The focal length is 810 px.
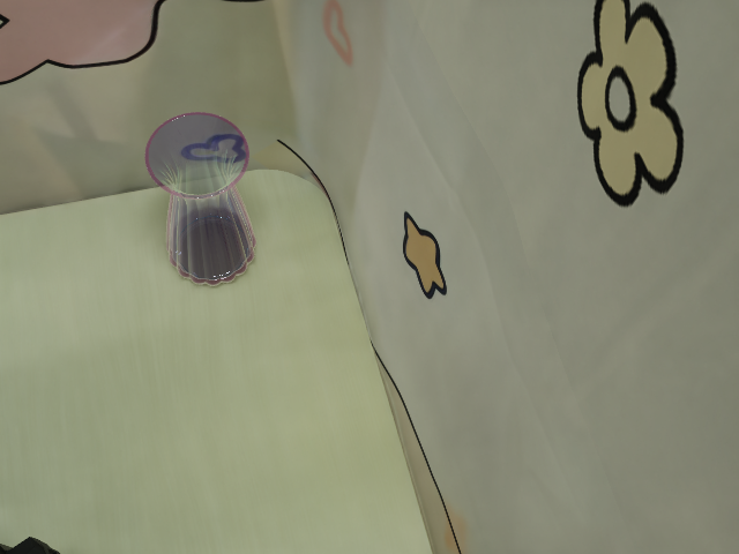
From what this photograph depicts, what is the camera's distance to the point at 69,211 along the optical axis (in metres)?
1.009

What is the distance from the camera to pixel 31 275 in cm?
96.8

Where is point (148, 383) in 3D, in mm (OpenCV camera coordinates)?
(-253, 122, 927)

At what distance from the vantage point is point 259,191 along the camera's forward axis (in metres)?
1.049

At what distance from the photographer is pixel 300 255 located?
101.6 cm

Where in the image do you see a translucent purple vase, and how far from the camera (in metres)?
(219, 157), 0.860 metres

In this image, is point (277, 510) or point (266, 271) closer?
point (277, 510)

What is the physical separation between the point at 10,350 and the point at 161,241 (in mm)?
213

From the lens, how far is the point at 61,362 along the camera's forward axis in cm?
92.7

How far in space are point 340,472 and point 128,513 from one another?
0.231m

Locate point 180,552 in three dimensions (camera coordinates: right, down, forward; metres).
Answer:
(-0.199, 0.291, 0.854)

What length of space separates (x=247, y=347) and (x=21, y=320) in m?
0.264

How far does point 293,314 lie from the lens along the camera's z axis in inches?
38.63

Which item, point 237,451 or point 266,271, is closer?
point 237,451

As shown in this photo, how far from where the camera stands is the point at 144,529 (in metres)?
0.860

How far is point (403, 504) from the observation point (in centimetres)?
89.9

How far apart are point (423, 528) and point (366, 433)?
0.398 feet

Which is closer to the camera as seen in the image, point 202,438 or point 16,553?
point 16,553
